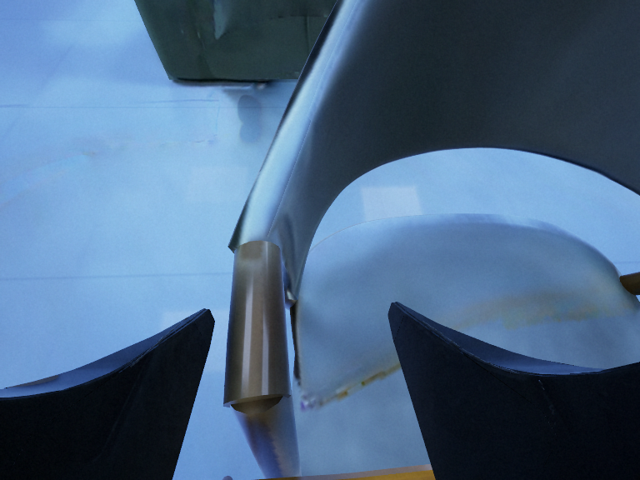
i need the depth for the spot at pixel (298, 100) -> 21.2 cm
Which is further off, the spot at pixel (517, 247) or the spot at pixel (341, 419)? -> the spot at pixel (517, 247)
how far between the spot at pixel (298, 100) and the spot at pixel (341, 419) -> 30.1 cm
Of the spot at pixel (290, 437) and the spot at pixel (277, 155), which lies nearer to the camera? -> the spot at pixel (290, 437)
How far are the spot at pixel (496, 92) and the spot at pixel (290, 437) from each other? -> 37.5 cm
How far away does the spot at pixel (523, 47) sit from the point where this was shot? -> 29.1 cm
